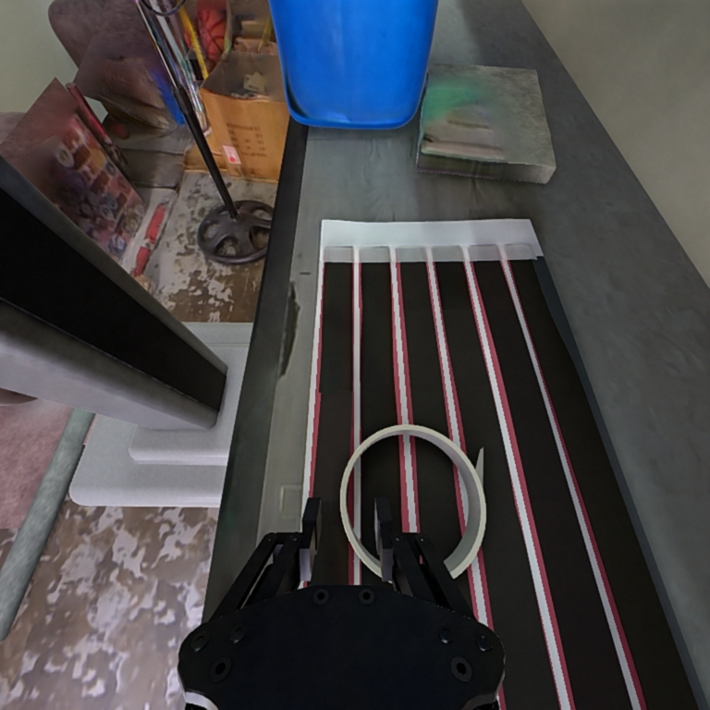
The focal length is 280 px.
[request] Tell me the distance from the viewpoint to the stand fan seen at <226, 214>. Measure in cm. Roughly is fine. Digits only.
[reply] 139
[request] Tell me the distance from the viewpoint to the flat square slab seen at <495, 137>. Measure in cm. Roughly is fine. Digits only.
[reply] 33
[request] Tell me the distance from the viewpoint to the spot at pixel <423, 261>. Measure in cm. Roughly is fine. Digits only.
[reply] 26
